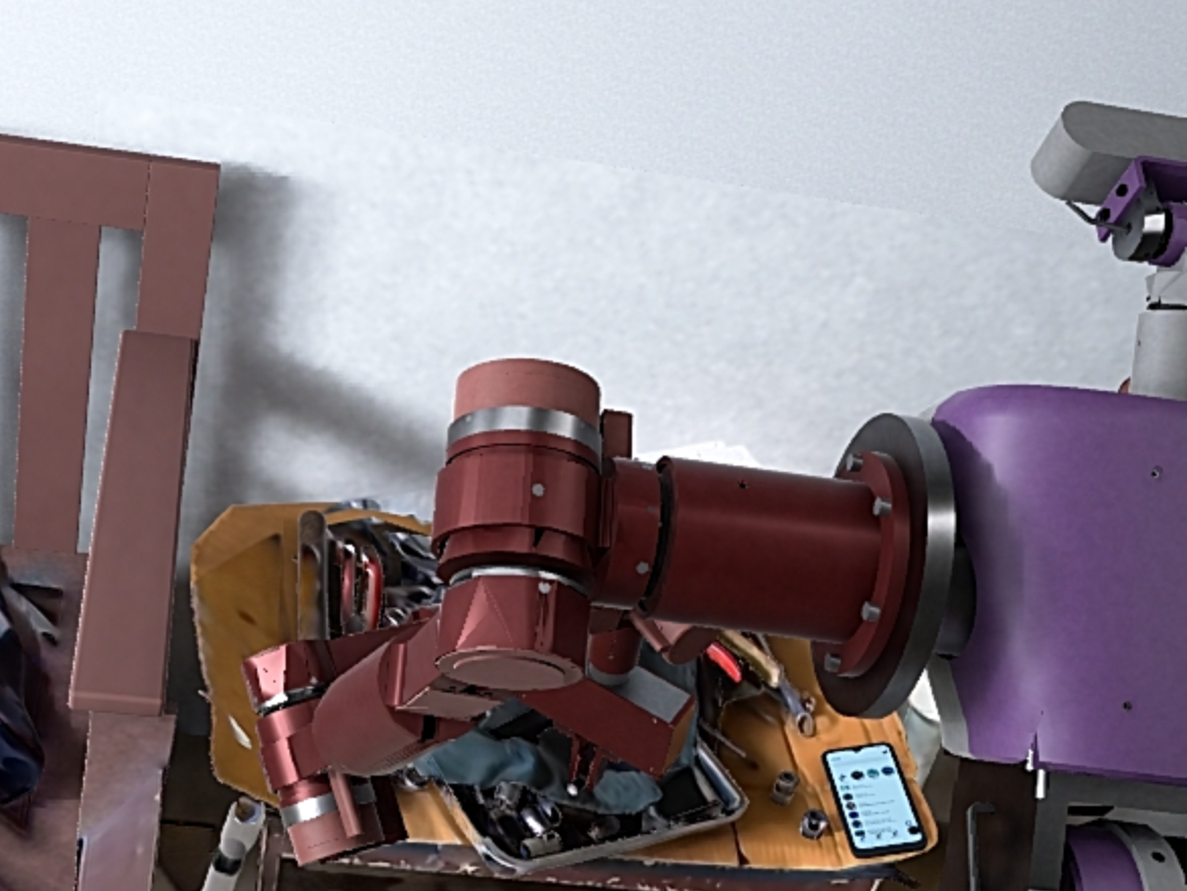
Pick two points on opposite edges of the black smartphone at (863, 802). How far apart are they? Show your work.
Real span ≈ 8.1 cm
Edges: (838, 811), (909, 788)
Span in pixels = √((909 − 838)² + (811 − 788)²) = 75 px
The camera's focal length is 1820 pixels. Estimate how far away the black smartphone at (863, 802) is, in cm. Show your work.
Depth = focal length × real span ÷ span in pixels = 1820 × 8.1 ÷ 75 = 196.6 cm
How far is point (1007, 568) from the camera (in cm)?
98.9
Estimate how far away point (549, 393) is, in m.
1.002
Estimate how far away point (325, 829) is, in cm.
129.8
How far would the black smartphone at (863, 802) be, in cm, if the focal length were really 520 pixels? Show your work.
Depth = focal length × real span ÷ span in pixels = 520 × 8.1 ÷ 75 = 56.2 cm
